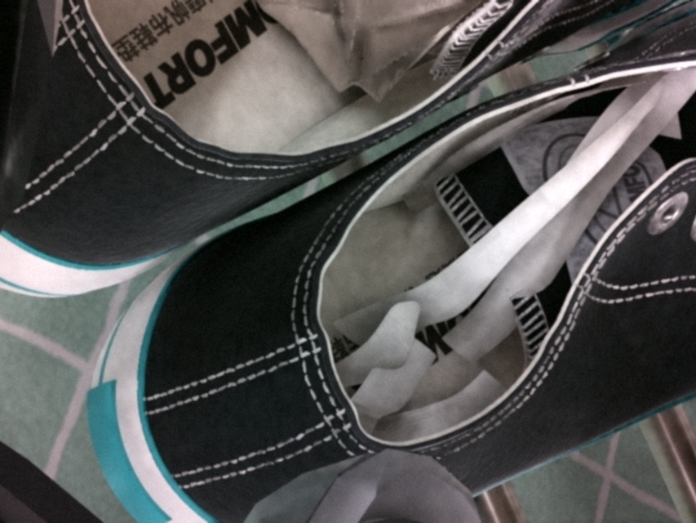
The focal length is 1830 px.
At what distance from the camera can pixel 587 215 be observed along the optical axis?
383 millimetres

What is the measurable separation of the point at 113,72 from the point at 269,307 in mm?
52

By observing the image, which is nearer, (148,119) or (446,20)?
(148,119)

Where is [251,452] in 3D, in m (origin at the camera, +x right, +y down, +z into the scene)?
(-0.017, 0.034, 0.328)

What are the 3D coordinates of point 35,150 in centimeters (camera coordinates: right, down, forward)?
(-5.4, -1.9, 31.9)

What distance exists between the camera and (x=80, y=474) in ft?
1.469

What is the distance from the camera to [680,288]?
1.296 feet

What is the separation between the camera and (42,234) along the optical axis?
13.20 inches

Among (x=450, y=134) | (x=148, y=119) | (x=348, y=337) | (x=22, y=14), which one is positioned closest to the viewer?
(x=22, y=14)

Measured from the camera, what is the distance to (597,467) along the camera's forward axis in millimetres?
534

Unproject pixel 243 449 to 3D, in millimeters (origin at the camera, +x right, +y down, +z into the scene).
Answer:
(-19, 34, 328)

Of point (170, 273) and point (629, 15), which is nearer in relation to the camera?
point (170, 273)

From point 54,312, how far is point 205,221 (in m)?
0.120

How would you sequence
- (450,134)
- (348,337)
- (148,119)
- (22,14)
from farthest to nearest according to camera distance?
(348,337) > (450,134) > (148,119) > (22,14)

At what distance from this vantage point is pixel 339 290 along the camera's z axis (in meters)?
0.390

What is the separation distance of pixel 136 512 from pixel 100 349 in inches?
3.99

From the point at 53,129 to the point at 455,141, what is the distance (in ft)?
0.358

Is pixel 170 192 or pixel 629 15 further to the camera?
pixel 629 15

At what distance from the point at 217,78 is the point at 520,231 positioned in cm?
7.2

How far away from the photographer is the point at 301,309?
0.320 metres

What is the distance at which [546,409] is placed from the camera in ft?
1.218

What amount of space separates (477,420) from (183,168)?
0.250ft

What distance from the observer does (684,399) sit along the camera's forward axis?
0.424m
